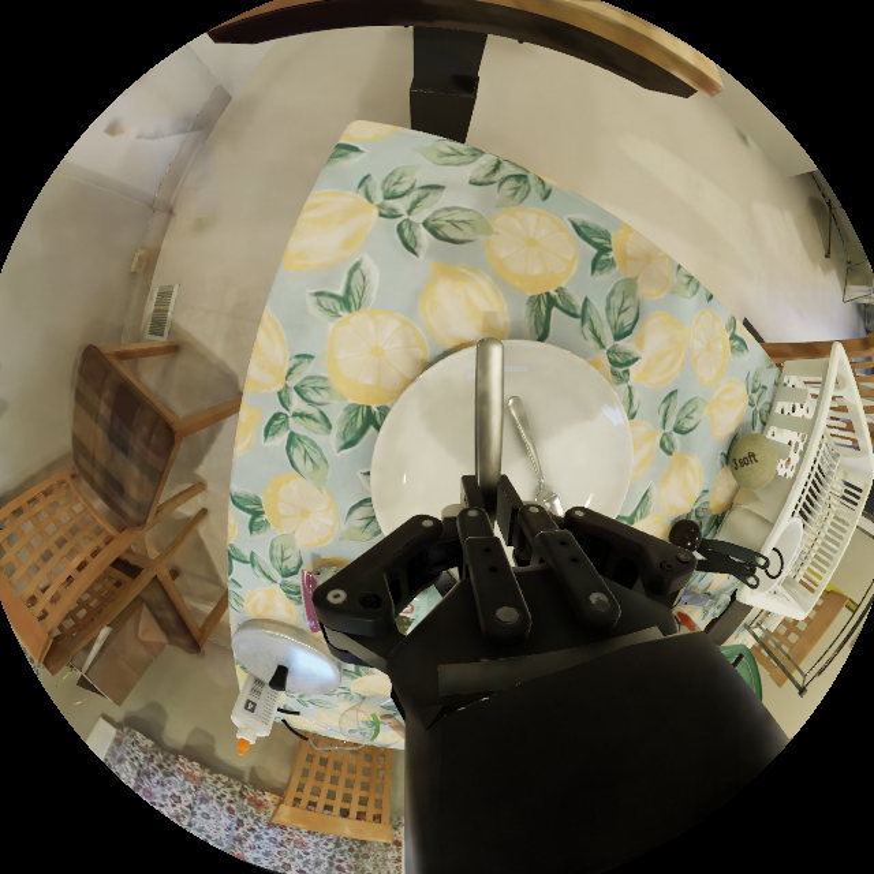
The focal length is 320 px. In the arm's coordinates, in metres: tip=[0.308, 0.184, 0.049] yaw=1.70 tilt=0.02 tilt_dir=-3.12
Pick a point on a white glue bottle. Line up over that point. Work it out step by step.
White glue bottle: pixel (253, 710)
Where the gripper would land: (462, 443)
Offset right in the picture ≈ -0.274 m
Offset up in the picture ≈ -0.356 m
Picture right, in the arm's axes = (cos(yaw), sin(yaw)) = (cos(1.70), sin(1.70)) = (-0.129, 0.992)
Picture up, in the arm's axes = (-sin(yaw), cos(yaw)) = (-0.992, -0.129)
Move = offset right × picture right + offset up × picture up = -0.274 × (-0.129, 0.992) + (-0.356) × (-0.992, -0.129) = (0.388, -0.226) m
Target = tip + move = (0.308, 0.184) + (0.388, -0.226) = (0.696, -0.042) m
Distance to move = √(0.388² + (-0.226)²) = 0.449 m
Lined up before the move (within 0.02 m)? 0.449 ≥ 0.02, so no
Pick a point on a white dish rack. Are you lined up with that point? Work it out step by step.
White dish rack: pixel (753, 529)
Where the gripper would land: (462, 443)
Offset right in the picture ≈ 0.360 m
Offset up in the picture ≈ -0.099 m
Picture right, in the arm's axes = (cos(yaw), sin(yaw)) = (cos(1.70), sin(1.70)) = (-0.129, 0.992)
Picture up, in the arm's axes = (-sin(yaw), cos(yaw)) = (-0.992, -0.129)
Move = offset right × picture right + offset up × picture up = 0.360 × (-0.129, 0.992) + (-0.099) × (-0.992, -0.129) = (0.052, 0.370) m
Target = tip + move = (0.308, 0.184) + (0.052, 0.370) = (0.360, 0.554) m
Distance to move = √(0.052² + 0.370²) = 0.374 m
Lined up (within 0.02 m)? 0.374 ≥ 0.02, so no
